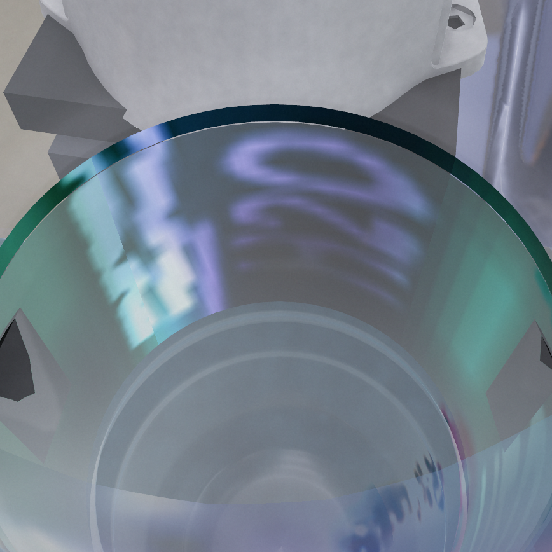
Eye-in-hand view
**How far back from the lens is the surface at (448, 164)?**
8.3 centimetres

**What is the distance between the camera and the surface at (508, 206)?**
7.8 centimetres

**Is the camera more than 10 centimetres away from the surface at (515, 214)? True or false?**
False

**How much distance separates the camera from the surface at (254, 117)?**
8.9 centimetres

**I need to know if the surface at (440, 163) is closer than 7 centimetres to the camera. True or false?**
False

